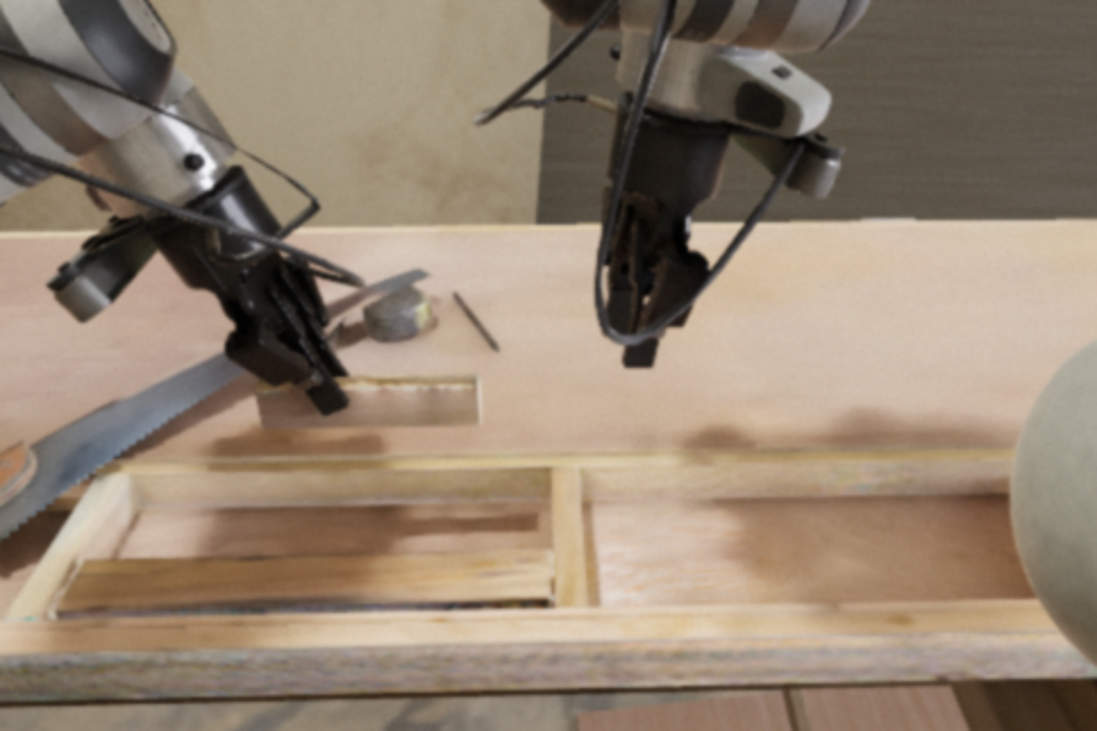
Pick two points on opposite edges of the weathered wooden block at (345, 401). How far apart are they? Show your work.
Real size ≈ 16.3 cm
Endpoints: (256, 403), (481, 399)
Apparent size = √((481 - 256)² + (403 - 399)²) = 225 px
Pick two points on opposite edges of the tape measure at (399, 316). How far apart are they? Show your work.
Real size ≈ 7.1 cm
Endpoints: (366, 333), (431, 300)
Apparent size = √((431 - 366)² + (333 - 300)²) = 73 px
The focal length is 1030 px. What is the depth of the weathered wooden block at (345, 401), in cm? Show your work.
Distance from the camera = focal length × real size / apparent size = 1030 × 16.3 / 225 = 74.6 cm
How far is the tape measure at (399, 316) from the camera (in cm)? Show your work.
Distance from the camera = focal length × real size / apparent size = 1030 × 7.1 / 73 = 100.2 cm
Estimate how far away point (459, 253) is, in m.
1.195
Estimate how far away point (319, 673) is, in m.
0.687
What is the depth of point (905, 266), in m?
1.164
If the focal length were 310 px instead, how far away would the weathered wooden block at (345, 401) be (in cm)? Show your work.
Distance from the camera = focal length × real size / apparent size = 310 × 16.3 / 225 = 22.5 cm
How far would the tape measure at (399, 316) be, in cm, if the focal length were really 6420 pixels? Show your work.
Distance from the camera = focal length × real size / apparent size = 6420 × 7.1 / 73 = 624.4 cm
